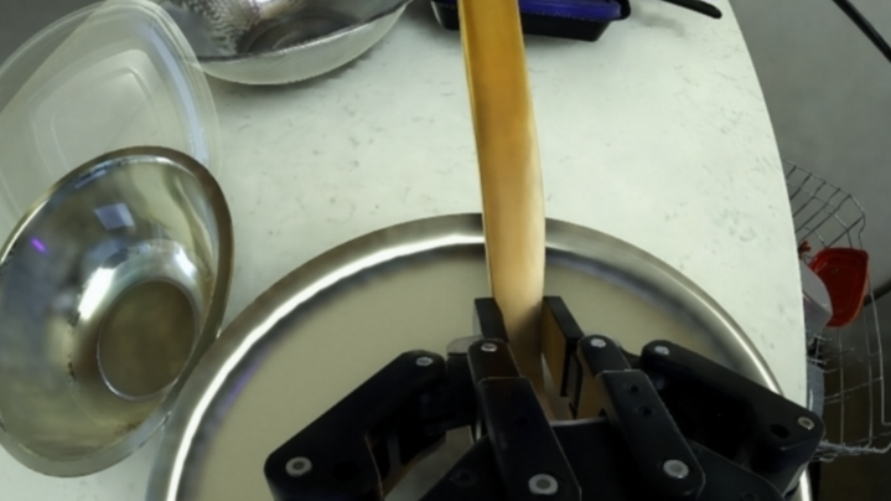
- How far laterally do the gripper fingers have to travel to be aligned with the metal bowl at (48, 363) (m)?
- 0.294 m left
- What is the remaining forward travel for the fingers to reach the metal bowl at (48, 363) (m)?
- Around 0.041 m
